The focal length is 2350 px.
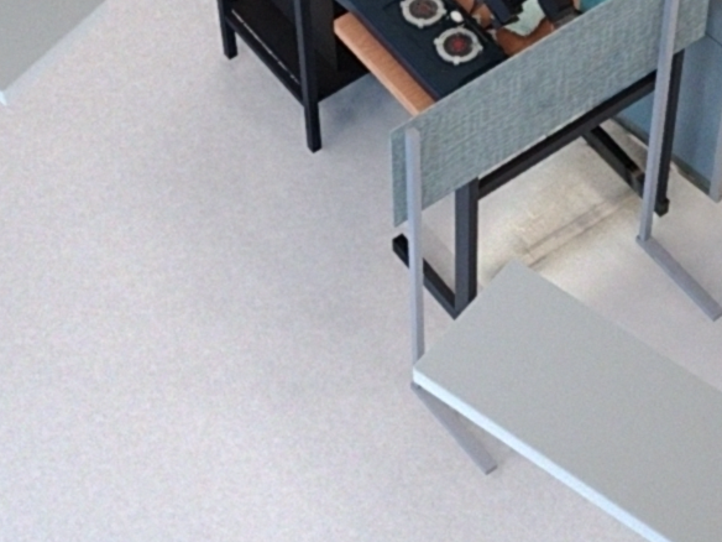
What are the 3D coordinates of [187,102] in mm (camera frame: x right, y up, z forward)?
(-395, 384, 5346)

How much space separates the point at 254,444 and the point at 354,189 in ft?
2.196

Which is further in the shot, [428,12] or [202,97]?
[202,97]

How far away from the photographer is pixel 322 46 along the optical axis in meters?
5.147

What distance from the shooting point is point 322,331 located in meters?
4.998

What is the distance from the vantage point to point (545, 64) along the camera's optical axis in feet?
14.135

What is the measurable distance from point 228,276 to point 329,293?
0.225m

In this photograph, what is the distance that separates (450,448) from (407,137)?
2.954 ft

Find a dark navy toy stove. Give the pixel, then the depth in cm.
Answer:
[433, 50], 443.9 cm

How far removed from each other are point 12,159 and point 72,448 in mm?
763

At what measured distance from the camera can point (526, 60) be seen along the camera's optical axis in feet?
13.947

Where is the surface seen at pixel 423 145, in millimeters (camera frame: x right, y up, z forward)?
(113, 227, 4239)

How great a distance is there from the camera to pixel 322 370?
4945 mm

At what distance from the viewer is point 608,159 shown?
519.1 centimetres

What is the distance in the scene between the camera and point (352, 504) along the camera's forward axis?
4770mm

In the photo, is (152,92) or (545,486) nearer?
(545,486)

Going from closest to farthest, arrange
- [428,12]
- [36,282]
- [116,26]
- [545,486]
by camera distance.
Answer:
1. [428,12]
2. [545,486]
3. [36,282]
4. [116,26]

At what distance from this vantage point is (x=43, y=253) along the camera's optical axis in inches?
202.07
